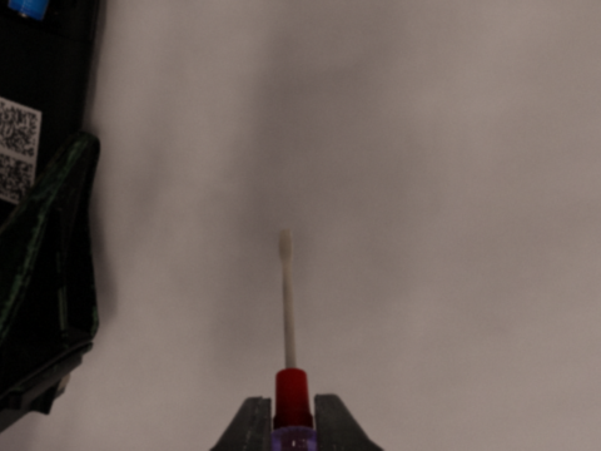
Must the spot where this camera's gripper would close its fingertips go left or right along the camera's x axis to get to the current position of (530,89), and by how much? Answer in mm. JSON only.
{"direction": "right", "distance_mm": 74}

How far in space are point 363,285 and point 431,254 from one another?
2.8 cm

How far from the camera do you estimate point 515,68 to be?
7.17 inches

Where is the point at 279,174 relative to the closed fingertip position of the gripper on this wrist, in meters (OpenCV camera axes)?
(-0.005, -0.058, 0.071)

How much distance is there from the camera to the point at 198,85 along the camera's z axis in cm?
20.3

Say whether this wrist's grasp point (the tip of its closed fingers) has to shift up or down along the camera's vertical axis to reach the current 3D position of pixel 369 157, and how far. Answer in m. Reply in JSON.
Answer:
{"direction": "up", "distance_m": 0.064}

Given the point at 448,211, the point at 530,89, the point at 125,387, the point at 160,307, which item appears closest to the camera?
the point at 530,89

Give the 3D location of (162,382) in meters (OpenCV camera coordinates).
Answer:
(-0.062, 0.070, 0.259)

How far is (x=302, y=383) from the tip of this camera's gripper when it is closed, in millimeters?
9

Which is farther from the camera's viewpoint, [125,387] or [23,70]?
[125,387]

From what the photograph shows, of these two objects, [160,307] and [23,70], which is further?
[160,307]

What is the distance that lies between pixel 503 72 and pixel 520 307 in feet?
0.280

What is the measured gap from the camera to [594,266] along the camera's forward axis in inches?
7.95

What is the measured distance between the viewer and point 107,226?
0.232 m

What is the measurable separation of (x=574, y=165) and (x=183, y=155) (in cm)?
13.5

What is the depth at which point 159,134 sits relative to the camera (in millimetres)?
212

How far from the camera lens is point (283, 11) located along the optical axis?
0.616ft

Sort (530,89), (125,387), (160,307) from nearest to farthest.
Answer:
(530,89), (160,307), (125,387)

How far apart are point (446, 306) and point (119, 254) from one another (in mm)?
131

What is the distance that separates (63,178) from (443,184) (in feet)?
0.427

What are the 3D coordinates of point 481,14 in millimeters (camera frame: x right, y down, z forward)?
(55, -64, 178)

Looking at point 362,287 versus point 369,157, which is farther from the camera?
point 362,287

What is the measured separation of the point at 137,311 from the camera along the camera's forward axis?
9.67 inches

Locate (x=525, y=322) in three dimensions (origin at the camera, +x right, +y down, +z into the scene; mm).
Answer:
(83, 36, 215)

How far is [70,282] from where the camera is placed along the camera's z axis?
221 mm

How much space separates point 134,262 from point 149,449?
0.329ft

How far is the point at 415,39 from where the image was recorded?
184 millimetres
